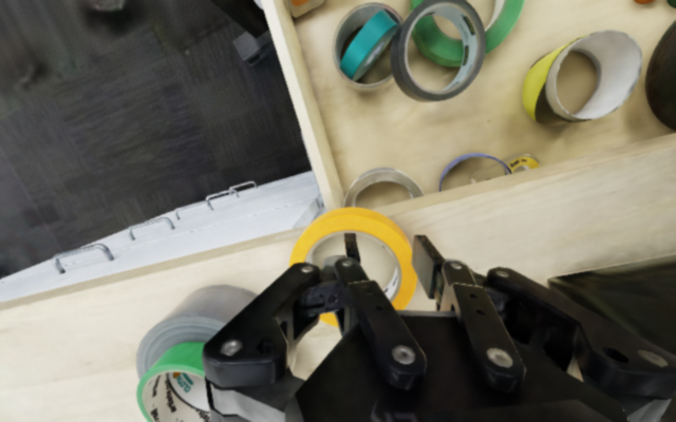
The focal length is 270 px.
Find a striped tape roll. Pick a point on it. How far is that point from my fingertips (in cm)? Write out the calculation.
Where the fingertips would meet: at (385, 247), depth ≈ 17.1 cm
Striped tape roll: at (615, 88), depth ≈ 28.4 cm
Forward = object depth − fingertip depth = 28.4 − 17.1 = 11.3 cm
Right of the fingertips ≈ 26.5 cm
Down from the fingertips ≈ -15.5 cm
Straight-line distance = √(forward² + right² + down²) = √(11.3² + 26.5² + (-15.5)²) = 32.7 cm
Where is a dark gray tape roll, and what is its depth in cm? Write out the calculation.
Location: (467, 17)
Opposite edges: (390, 51), (485, 51)
Span in pixels = 485 − 390 = 95 px
True span ≈ 9.8 cm
Depth = focal length × true span / span in pixels = 270 × 9.8 / 95 = 27.9 cm
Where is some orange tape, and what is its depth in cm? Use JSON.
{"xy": [326, 226], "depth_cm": 21.1}
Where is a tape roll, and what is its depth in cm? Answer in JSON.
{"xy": [388, 175], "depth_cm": 32.5}
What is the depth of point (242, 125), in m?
1.098
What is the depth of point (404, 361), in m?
0.067
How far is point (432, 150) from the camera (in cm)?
35.5
